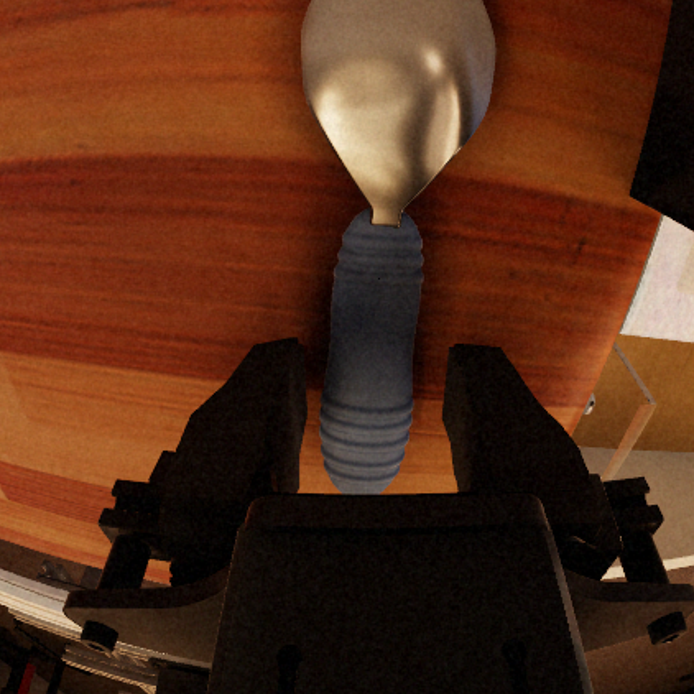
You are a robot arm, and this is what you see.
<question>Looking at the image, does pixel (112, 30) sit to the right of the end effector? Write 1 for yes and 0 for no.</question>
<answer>0</answer>
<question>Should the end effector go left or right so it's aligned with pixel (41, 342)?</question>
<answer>left</answer>
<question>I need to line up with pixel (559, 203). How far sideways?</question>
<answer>right 3.9 cm</answer>
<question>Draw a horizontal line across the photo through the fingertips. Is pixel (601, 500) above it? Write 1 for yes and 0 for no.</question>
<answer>0</answer>
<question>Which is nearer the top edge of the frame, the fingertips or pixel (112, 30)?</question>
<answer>pixel (112, 30)</answer>
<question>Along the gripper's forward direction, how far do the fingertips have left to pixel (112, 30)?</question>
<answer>0.8 cm</answer>
